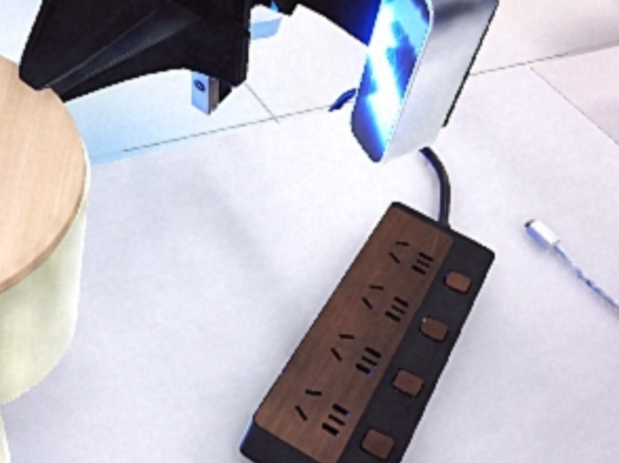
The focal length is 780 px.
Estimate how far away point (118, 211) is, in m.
0.467
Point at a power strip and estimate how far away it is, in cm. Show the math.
Pixel: (363, 346)
Opposite edges: (314, 320), (433, 393)
Span in the image = sqrt((433 - 314)**2 + (393 - 320)**2) = 140 px
Physical span ~ 6.8 cm
Distance from the camera = focal length * physical span / span in the image = 780 * 6.8 / 140 = 37.9 cm
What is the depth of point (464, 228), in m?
0.516
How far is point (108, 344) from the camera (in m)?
0.406
